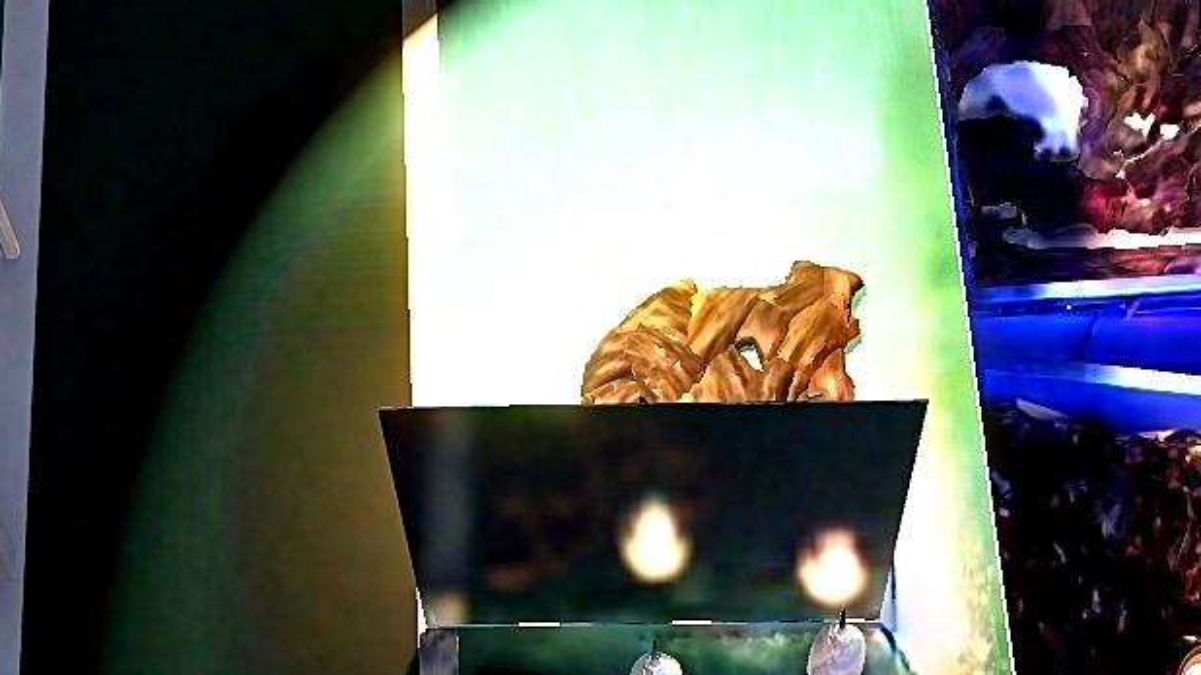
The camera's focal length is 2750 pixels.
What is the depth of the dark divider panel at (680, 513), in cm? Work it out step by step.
Real span: about 33.4 cm
Endpoints: (402, 517), (903, 510)
Span in pixels = sqrt((903 - 402)^2 + (517 - 510)^2) = 501 px
Depth = focal length * real span / span in pixels = 2750 * 33.4 / 501 = 183.3 cm
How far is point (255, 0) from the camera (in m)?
2.304
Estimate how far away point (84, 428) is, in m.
2.123
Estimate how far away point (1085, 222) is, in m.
2.505
